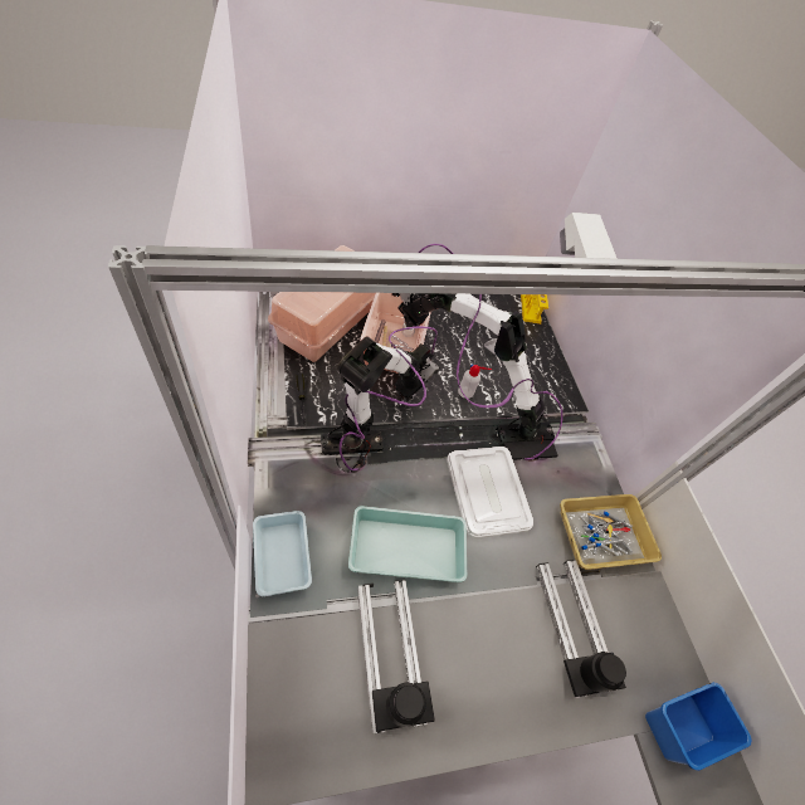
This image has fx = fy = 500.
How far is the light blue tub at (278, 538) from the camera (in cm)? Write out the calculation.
Actual size ≈ 21.7 cm
Opposite edges: (276, 514), (284, 592)
Size in pixels = sqrt((284 - 276)^2 + (592 - 514)^2) = 78 px
Distance from the camera = focal length * actual size / size in pixels = 500 * 21.7 / 78 = 139.1 cm
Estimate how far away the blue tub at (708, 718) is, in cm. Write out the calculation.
Actual size ≈ 20.6 cm
Opposite edges: (660, 747), (735, 710)
Size in pixels = sqrt((735 - 660)^2 + (747 - 710)^2) = 84 px
Distance from the camera = focal length * actual size / size in pixels = 500 * 20.6 / 84 = 122.6 cm
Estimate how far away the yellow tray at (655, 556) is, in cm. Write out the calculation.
Actual size ≈ 22.9 cm
Opposite edges: (606, 495), (614, 567)
Size in pixels = sqrt((614 - 606)^2 + (567 - 495)^2) = 72 px
Distance from the camera = focal length * actual size / size in pixels = 500 * 22.9 / 72 = 159.0 cm
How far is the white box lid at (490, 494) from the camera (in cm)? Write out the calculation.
Actual size ≈ 29.3 cm
Opposite edges: (478, 449), (501, 534)
Size in pixels = sqrt((501 - 478)^2 + (534 - 449)^2) = 88 px
Distance from the camera = focal length * actual size / size in pixels = 500 * 29.3 / 88 = 166.5 cm
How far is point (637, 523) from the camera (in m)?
1.600
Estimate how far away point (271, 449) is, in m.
1.603
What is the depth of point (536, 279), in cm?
71.4
